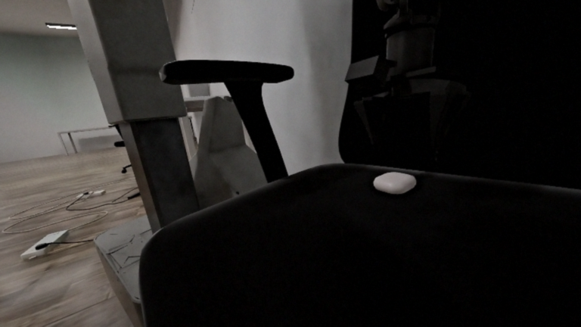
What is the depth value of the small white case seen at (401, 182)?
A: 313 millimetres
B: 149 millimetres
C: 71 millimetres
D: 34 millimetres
A
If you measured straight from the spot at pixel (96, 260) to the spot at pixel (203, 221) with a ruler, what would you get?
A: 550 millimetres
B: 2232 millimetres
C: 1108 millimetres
C
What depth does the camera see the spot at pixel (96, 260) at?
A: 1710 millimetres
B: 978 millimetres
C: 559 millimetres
B
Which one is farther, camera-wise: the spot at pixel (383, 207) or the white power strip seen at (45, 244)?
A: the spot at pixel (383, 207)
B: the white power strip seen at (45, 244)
B
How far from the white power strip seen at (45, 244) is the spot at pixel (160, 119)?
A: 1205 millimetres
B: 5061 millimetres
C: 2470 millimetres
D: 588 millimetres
A
